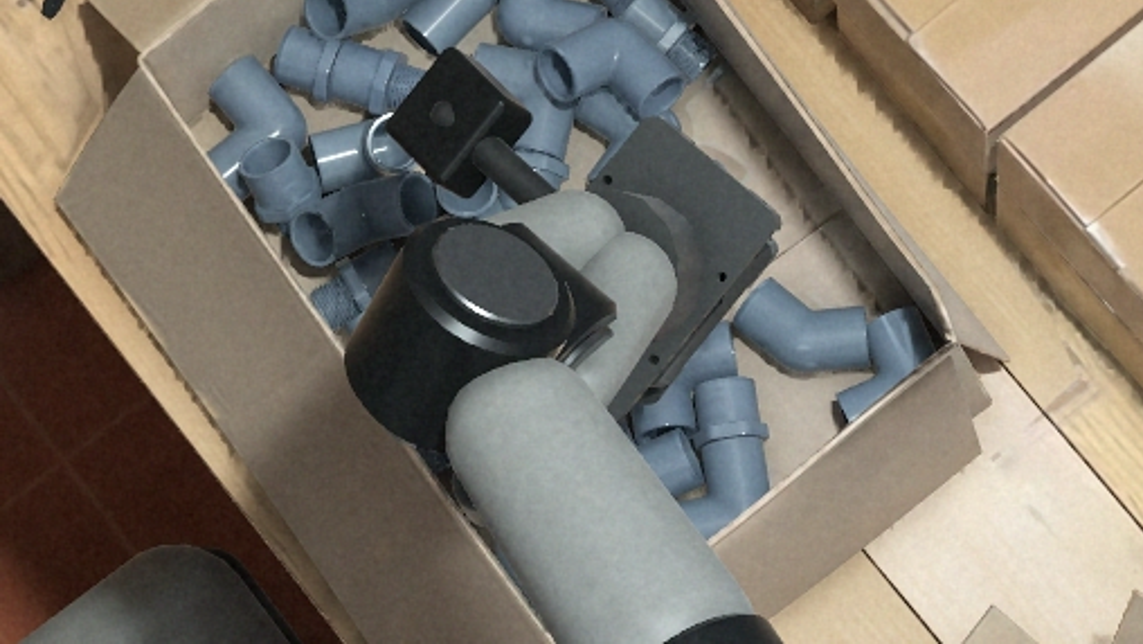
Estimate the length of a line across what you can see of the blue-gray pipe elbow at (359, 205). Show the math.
Physical size ≈ 2.6 cm
Edge pixels: (352, 184), (373, 241)
Size in the image = √((373 − 352)² + (241 − 184)²) = 61 px
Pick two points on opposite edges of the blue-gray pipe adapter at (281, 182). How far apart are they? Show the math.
Physical size ≈ 2.8 cm
Edge pixels: (254, 204), (305, 164)
Size in the image = √((305 − 254)² + (204 − 164)²) = 65 px
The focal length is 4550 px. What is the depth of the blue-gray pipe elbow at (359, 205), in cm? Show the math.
Depth = focal length × physical size ÷ size in the image = 4550 × 2.6 ÷ 61 = 193.9 cm
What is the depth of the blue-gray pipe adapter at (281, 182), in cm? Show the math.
Depth = focal length × physical size ÷ size in the image = 4550 × 2.8 ÷ 65 = 196.0 cm
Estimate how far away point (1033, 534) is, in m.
1.902
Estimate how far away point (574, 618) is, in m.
1.473
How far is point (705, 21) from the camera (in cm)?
194.9
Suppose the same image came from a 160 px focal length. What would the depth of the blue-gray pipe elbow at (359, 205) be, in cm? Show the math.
Depth = focal length × physical size ÷ size in the image = 160 × 2.6 ÷ 61 = 6.8 cm
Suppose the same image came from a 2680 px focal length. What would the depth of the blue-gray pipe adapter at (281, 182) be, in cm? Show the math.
Depth = focal length × physical size ÷ size in the image = 2680 × 2.8 ÷ 65 = 115.4 cm
